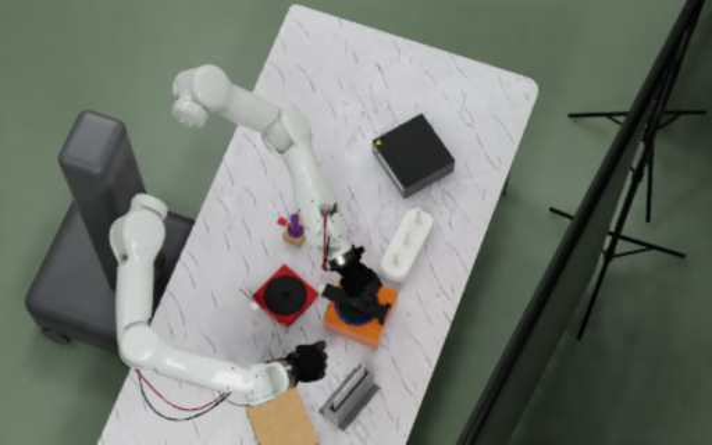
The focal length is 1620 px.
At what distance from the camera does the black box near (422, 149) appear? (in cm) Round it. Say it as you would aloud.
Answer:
Four hundred sixty-nine centimetres
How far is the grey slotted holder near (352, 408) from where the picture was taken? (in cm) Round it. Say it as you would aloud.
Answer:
Four hundred forty-five centimetres
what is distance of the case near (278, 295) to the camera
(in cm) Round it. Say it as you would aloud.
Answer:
Four hundred fifty-nine centimetres
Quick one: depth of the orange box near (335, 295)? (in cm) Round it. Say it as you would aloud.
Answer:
Four hundred forty-nine centimetres
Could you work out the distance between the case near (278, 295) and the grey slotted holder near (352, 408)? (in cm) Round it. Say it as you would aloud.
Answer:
Thirty-nine centimetres
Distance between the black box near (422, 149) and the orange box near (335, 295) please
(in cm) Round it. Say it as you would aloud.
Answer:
Fifty-two centimetres
